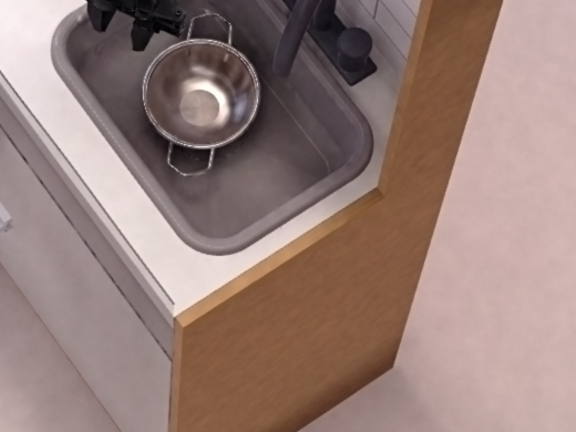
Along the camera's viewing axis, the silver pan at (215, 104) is 204cm out.
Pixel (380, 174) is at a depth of 194cm.
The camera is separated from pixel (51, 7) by 201cm.
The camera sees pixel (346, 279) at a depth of 209cm.
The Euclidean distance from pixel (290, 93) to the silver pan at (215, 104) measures 6cm.
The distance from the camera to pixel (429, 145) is 192cm.
